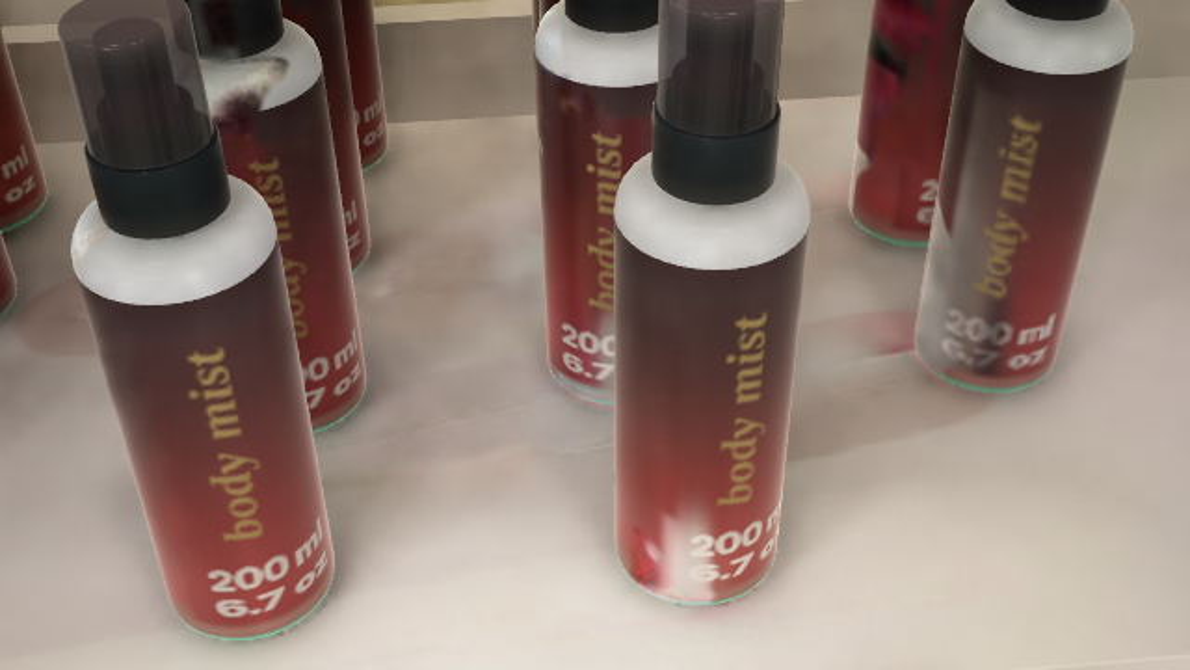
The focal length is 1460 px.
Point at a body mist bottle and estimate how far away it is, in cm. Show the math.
Location: (1010, 86)
Edges: (938, 177), (1093, 203)
Size in the image = √((1093 − 938)² + (203 − 177)²) = 157 px
Real size ≈ 4.6 cm
Depth = focal length × real size ÷ size in the image = 1460 × 4.6 ÷ 157 = 42.8 cm
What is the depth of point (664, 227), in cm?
33.4
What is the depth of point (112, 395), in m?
0.355
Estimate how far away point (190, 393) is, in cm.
34.2
